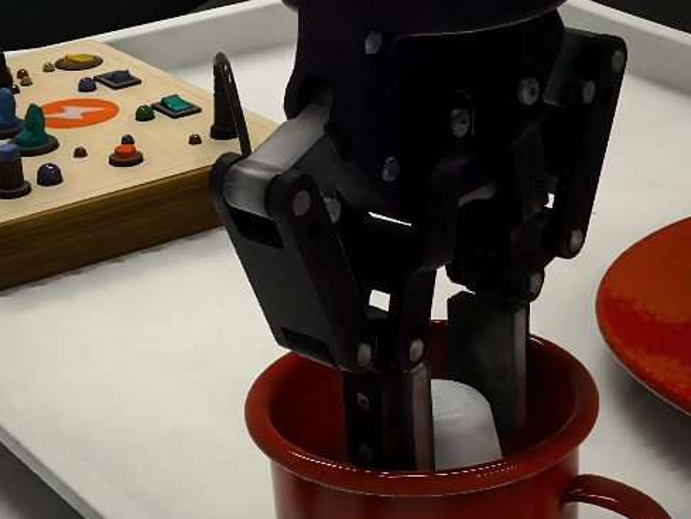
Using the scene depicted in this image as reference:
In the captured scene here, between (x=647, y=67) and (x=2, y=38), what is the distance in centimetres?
133.7

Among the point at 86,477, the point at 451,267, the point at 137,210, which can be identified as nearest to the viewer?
the point at 451,267

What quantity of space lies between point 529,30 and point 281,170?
0.085 meters

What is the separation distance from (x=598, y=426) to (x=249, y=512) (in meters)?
0.123

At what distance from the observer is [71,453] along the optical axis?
0.635m

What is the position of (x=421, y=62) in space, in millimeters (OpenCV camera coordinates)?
(18, -46, 484)

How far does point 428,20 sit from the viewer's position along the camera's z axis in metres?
0.461

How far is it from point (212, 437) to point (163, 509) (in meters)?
0.048

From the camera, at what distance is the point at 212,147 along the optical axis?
86.6 centimetres

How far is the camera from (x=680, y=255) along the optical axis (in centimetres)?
76.9

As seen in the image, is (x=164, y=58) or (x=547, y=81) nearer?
(x=547, y=81)

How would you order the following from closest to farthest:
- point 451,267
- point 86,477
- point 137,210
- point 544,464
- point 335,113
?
point 335,113
point 544,464
point 451,267
point 86,477
point 137,210

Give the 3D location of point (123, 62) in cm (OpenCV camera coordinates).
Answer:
(-10.5, -9.3, 98.0)

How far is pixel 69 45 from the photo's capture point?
1.010 m

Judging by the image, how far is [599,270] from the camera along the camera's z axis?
2.646ft

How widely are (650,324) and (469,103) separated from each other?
0.245 m

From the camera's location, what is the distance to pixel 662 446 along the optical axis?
0.672m

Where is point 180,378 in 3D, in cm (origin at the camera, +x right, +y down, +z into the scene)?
(-5.8, 4.2, 73.4)

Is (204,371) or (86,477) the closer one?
(86,477)

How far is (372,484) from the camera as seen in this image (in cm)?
49.8

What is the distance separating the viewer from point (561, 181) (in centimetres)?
54.3

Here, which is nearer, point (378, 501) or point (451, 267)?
point (378, 501)

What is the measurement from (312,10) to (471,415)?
0.121 m
